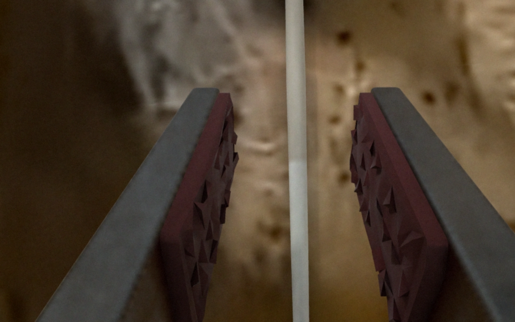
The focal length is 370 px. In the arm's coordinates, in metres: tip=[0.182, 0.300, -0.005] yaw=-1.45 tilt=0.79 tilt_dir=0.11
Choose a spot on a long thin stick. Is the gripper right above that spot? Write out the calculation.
Long thin stick: at (296, 78)
Where the gripper would land: (290, 150)
Error right in the image ≈ 0.002 m
Error up in the image ≈ 0.018 m
Image right, in the arm's axes = (cos(yaw), sin(yaw)) = (cos(-1.45), sin(-1.45)) = (0.121, -0.993)
Image up, in the arm's axes = (-sin(yaw), cos(yaw)) = (0.993, 0.121)
Move = error right * image right + error up * image up = 0.002 * (0.121, -0.993) + 0.018 * (0.993, 0.121) = (0.018, 0.000) m
Target = tip + move = (0.182, 0.300) + (0.018, 0.000) = (0.200, 0.300) m
Distance to move = sqrt(0.018^2 + 0.000^2) = 0.018 m
Lined up (within 0.02 m)? 0.018 < 0.02, so yes
